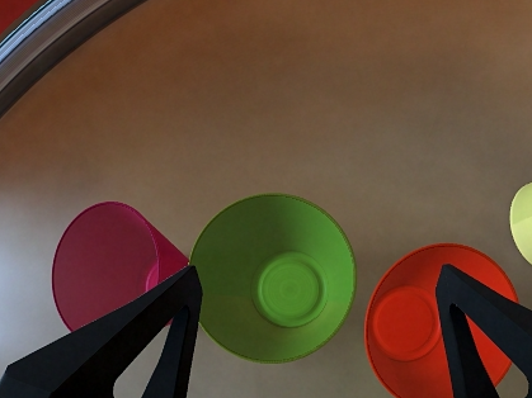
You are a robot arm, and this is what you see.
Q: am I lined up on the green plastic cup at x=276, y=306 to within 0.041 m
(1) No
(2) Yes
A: 1
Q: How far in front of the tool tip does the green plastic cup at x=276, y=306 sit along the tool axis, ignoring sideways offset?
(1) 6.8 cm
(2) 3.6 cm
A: 1
